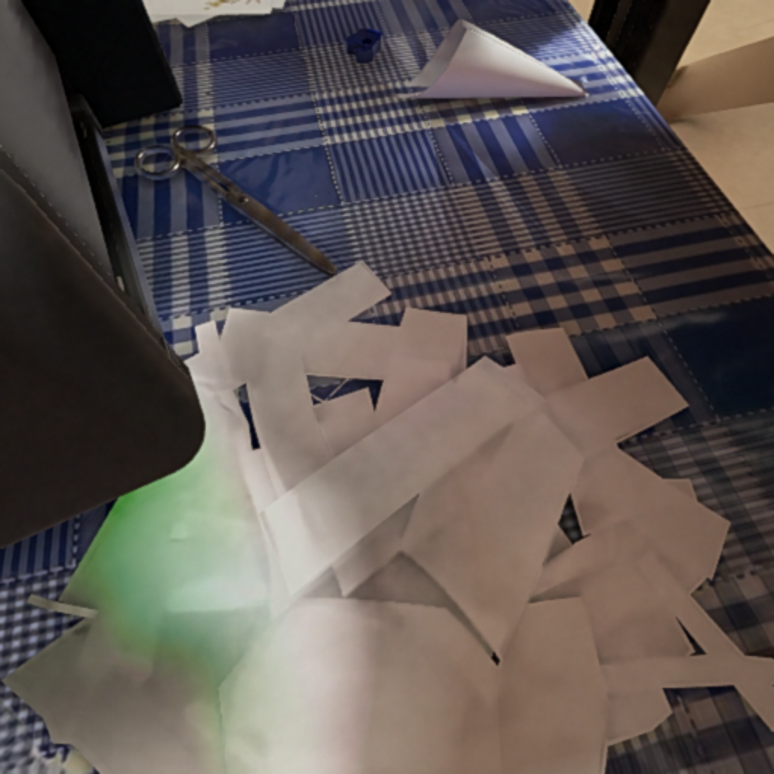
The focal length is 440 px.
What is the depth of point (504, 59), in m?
0.309
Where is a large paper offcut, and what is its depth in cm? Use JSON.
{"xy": [349, 482], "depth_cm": 18.9}
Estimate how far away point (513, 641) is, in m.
0.164
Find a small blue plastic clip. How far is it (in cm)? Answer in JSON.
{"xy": [360, 43], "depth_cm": 35.6}
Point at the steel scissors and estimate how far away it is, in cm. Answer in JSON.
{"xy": [242, 204], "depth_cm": 28.1}
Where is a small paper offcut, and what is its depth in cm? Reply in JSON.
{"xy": [535, 733], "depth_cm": 15.7}
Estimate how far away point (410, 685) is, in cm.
15.9
